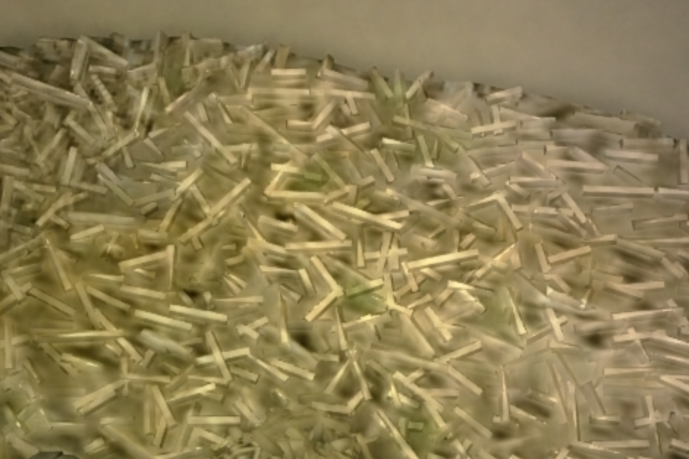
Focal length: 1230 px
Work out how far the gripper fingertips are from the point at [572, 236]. 58 mm
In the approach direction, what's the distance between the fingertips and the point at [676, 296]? 40 mm
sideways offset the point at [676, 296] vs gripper Right: 54 mm
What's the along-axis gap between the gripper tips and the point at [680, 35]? 58 mm
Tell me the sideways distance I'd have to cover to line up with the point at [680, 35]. Right: 49 mm
